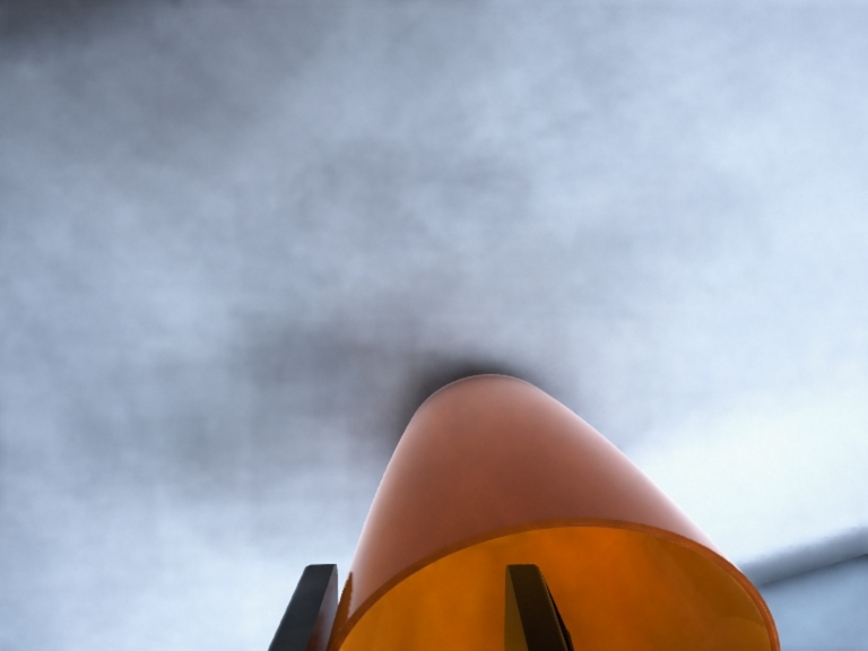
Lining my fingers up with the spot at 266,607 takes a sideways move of 5.4 centimetres left.
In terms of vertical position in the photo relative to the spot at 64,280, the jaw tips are further down.
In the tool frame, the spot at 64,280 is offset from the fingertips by 9.3 centimetres left, 6.7 centimetres up and 3.4 centimetres forward.
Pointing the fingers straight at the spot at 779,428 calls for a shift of 10.9 centimetres right and 2.1 centimetres up.
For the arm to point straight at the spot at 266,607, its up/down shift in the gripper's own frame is 4.2 centimetres down.
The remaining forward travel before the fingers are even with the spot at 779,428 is 5.8 centimetres.
